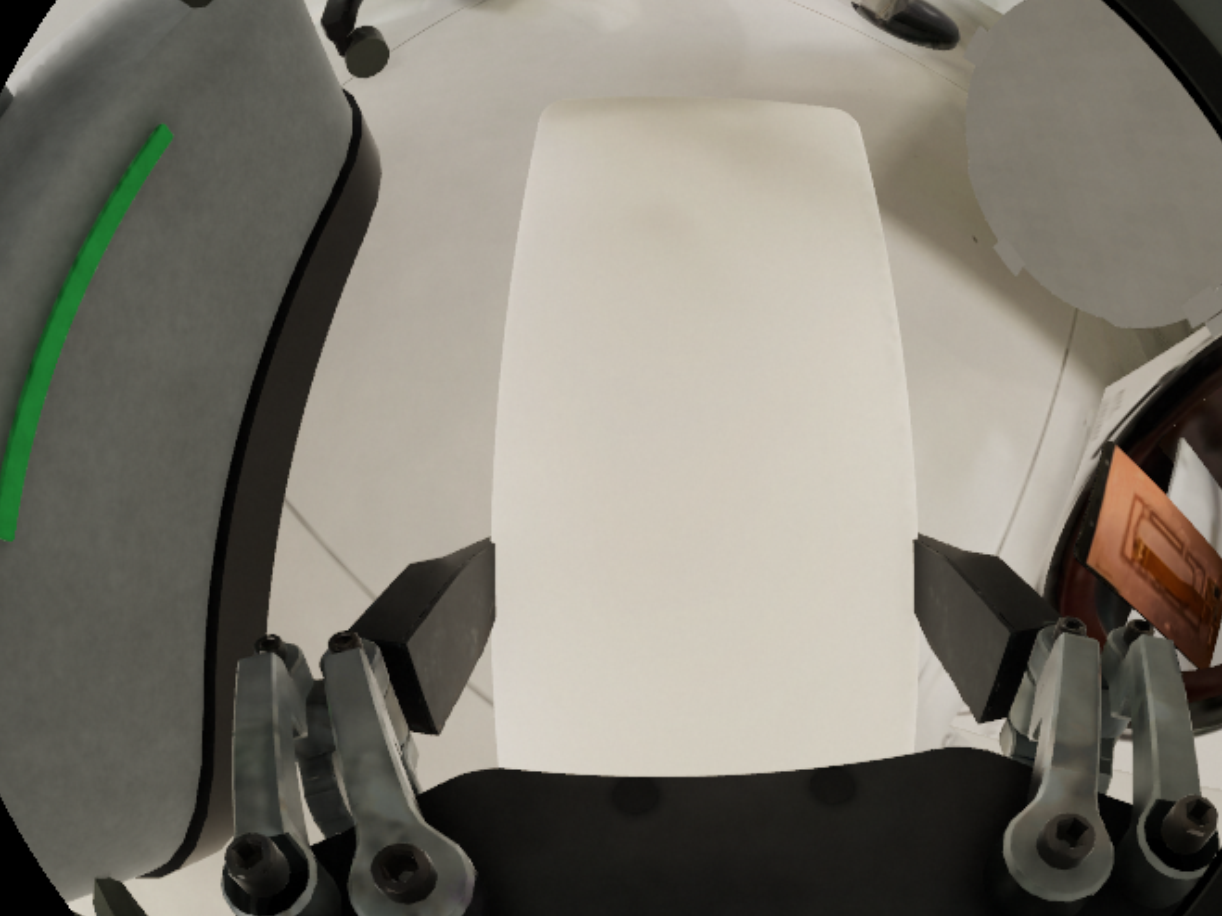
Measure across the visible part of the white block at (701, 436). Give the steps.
Physical size ≈ 9.5 cm
Edges: (495, 436), (912, 436)
Apparent size = 912 − 495 = 417 px
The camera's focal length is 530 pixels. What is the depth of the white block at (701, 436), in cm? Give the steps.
Distance from the camera = focal length × physical size / apparent size = 530 × 9.5 / 417 = 12.1 cm
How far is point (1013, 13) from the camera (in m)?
0.215
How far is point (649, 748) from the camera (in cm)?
10.4
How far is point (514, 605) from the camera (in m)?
0.109
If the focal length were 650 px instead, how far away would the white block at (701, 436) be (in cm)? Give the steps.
Distance from the camera = focal length × physical size / apparent size = 650 × 9.5 / 417 = 14.8 cm
